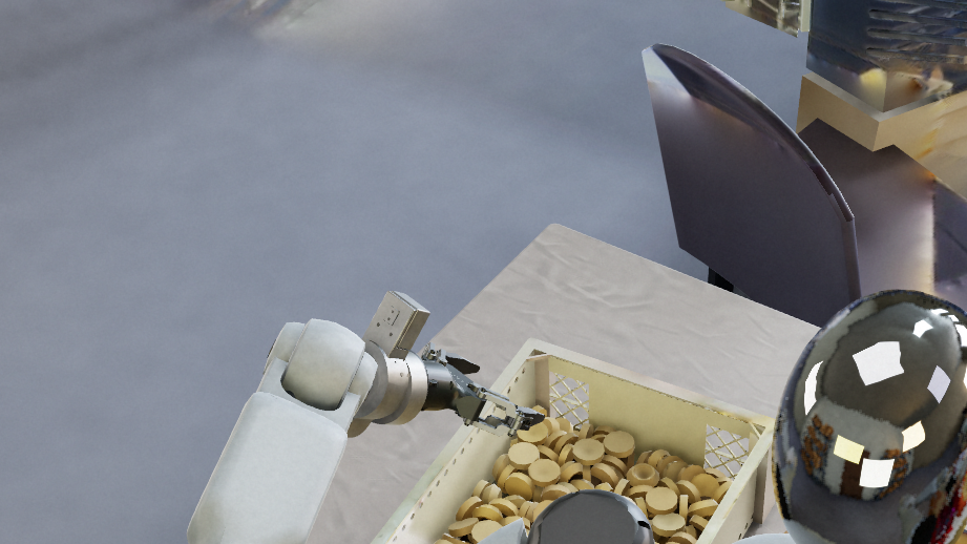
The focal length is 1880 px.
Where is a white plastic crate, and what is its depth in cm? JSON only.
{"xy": [612, 398], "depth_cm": 224.3}
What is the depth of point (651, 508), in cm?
217.4
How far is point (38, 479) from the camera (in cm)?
337.2
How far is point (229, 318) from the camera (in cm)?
368.4
